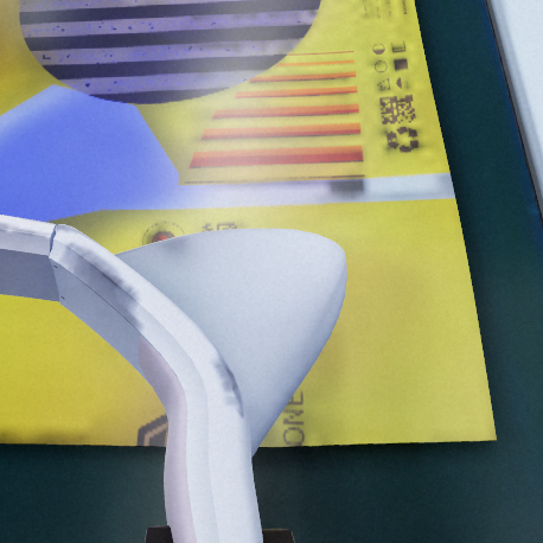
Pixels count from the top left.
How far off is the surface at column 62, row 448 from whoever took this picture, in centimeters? 20.3 cm.
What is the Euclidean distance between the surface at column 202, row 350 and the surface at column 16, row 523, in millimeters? 108 mm.
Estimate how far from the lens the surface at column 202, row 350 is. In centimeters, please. 13.6 cm.
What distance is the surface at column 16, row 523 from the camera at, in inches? 7.6 in.
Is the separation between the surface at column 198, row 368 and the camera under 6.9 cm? Nope.
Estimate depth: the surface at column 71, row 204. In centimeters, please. 24.4 cm.
